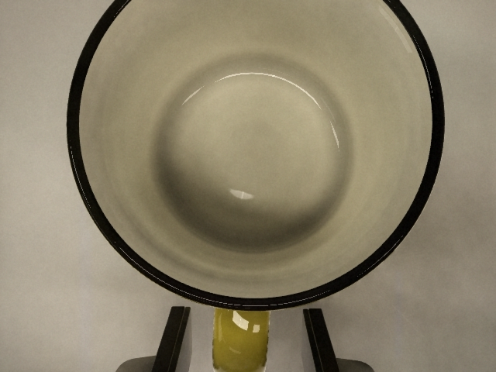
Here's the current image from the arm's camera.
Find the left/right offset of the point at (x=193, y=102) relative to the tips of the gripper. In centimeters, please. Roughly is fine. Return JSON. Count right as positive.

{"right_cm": -2}

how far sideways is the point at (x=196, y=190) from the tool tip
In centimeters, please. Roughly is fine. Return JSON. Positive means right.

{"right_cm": -2}

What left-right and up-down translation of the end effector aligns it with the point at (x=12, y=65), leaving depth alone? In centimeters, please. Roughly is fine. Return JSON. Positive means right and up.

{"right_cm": -11, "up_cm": 9}

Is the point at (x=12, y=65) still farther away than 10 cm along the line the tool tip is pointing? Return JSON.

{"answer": false}

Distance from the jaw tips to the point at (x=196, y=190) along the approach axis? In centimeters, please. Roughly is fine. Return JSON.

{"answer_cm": 4}

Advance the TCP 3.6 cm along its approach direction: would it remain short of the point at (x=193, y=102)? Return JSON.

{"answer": true}

